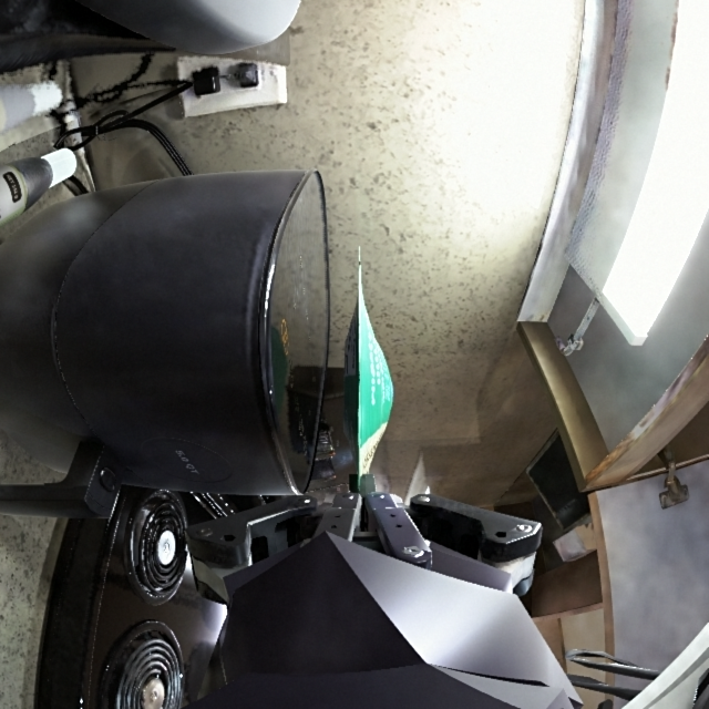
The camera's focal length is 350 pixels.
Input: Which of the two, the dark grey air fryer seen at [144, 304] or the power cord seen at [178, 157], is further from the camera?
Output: The power cord.
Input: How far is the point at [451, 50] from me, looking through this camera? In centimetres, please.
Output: 25.0 cm.
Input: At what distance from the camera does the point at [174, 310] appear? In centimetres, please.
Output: 15.8 cm.
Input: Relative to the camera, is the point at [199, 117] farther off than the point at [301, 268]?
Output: Yes.
